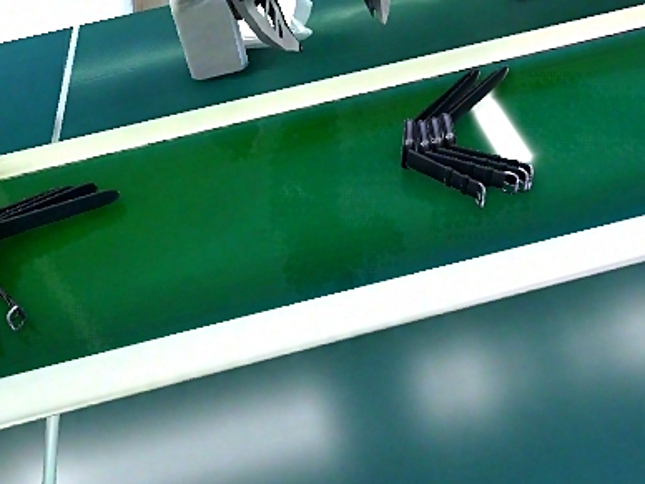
> Does point 42,356 fall at a range of less than 100 cm from the camera?
yes
> What's the distance to point 576,177 from the camera position?
63.4 cm
> For this image, determine the depth of point 4,212.
66.4 cm
> What is the distance between the camera and point 580,479?
45.3 cm
